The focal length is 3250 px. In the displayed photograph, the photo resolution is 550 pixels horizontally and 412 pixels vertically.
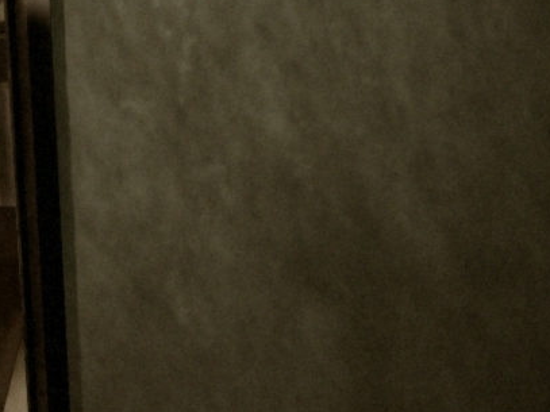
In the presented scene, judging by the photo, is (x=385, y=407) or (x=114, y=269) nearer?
(x=114, y=269)

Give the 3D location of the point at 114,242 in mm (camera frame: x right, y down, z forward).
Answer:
(-212, 48, 4286)

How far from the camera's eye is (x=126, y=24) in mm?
4098

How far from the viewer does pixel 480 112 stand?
14.303ft

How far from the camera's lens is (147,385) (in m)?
4.443

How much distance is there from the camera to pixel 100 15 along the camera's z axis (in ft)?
13.379

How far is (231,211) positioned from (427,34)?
35.2 cm

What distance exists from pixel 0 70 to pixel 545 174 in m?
0.758

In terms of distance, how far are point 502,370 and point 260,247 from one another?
1.541ft

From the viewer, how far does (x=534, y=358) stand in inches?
182.79

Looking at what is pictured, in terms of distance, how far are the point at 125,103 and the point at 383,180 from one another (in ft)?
1.336

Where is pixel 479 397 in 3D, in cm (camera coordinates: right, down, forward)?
(29.1, 27.4, 465.2)

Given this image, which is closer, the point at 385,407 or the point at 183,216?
the point at 183,216

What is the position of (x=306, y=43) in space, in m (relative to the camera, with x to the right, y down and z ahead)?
(0.040, -0.210, 4.204)

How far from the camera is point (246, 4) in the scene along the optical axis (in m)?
4.140

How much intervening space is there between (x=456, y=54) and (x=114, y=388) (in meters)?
0.655

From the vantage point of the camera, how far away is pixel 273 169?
4.302 m

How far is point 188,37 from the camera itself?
413.9 centimetres

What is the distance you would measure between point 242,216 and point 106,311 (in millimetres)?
223

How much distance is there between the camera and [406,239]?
14.577 ft
